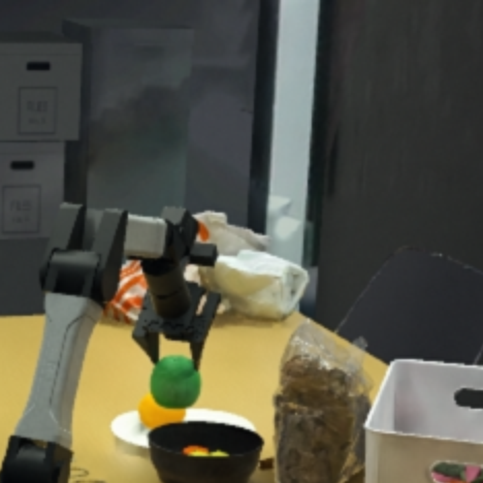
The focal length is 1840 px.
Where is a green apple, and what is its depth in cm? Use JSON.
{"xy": [180, 389], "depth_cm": 277.0}
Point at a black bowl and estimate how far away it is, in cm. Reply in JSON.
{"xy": [170, 467], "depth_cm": 262.9}
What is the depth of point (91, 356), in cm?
337.1
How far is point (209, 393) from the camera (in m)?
3.157
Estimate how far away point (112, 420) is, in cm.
299.3
